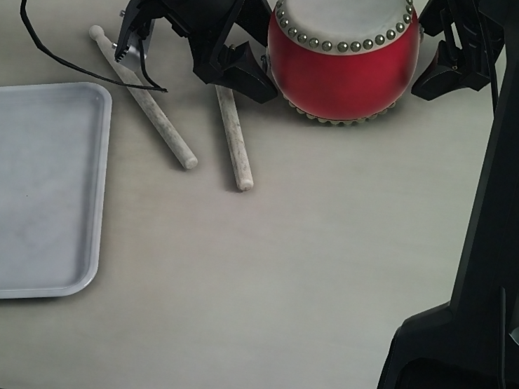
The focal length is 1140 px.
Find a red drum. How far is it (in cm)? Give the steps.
Position in the image: (344, 31)
Edge pixels: (263, 55), (417, 55)
Size in the image = 417 - 263 = 154 px
True size ≈ 14.1 cm
Distance from the camera = focal length · true size / size in the image = 1140 · 14.1 / 154 = 104.4 cm
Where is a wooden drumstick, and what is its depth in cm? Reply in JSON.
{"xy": [173, 141], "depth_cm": 106.6}
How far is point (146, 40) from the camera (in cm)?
107.3
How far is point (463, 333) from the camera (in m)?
0.651
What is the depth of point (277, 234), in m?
0.998
